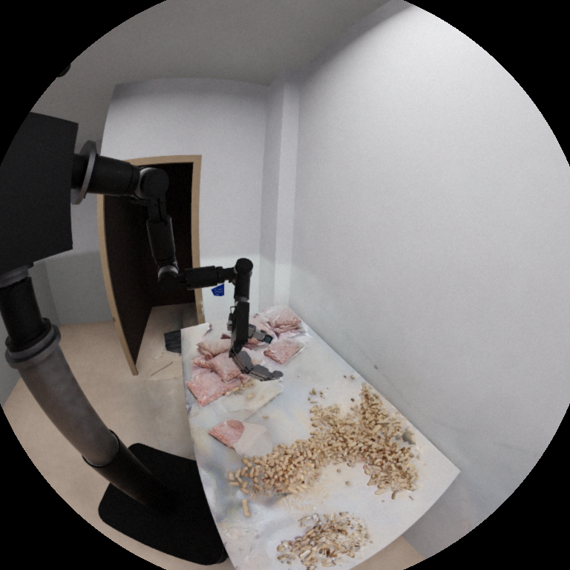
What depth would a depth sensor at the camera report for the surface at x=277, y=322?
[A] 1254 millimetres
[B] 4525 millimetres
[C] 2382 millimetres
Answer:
A
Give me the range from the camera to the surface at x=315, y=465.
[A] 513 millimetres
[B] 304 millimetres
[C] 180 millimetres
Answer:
A
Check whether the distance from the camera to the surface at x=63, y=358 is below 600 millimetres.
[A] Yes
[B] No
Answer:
A
